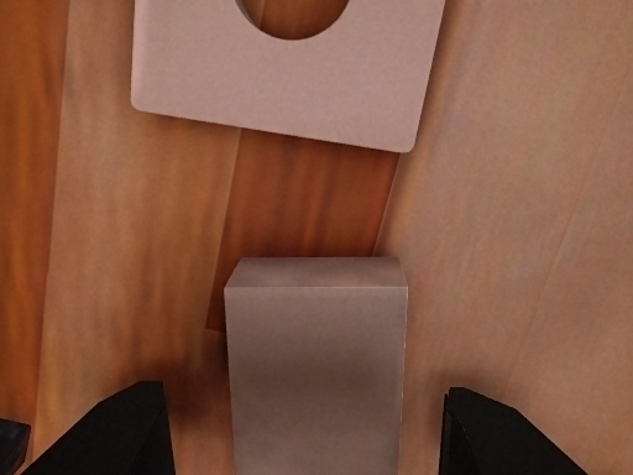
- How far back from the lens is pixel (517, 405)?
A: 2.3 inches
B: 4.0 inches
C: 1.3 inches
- B: 4.0 inches
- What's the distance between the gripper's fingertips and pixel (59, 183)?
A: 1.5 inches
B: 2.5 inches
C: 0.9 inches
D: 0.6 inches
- B: 2.5 inches
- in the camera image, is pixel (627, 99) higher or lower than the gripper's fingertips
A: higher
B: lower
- A: higher
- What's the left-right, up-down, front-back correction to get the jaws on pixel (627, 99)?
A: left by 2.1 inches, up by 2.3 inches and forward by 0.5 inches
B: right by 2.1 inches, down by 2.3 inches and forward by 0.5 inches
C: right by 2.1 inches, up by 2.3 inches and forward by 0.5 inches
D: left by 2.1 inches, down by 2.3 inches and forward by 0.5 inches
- C: right by 2.1 inches, up by 2.3 inches and forward by 0.5 inches
